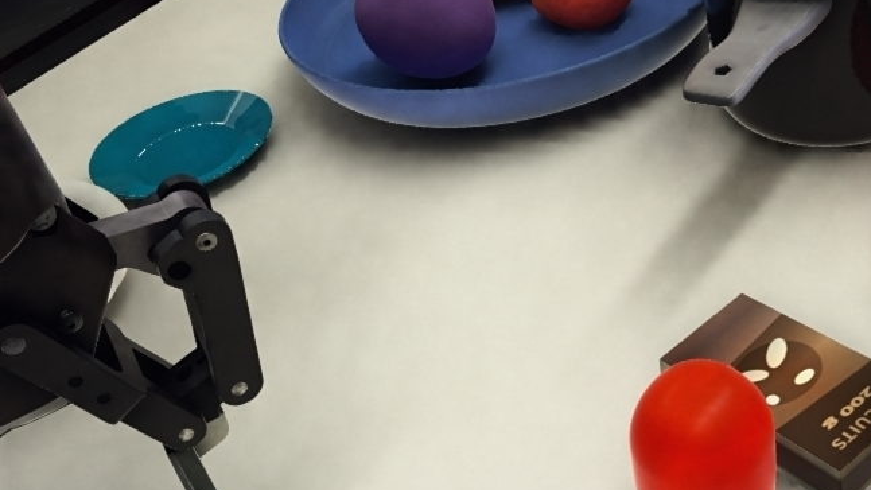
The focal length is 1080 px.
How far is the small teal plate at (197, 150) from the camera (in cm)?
56.6
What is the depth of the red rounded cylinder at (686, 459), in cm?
30.0
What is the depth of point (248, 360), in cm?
29.4
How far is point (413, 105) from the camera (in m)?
0.508
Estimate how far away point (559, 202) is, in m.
0.482
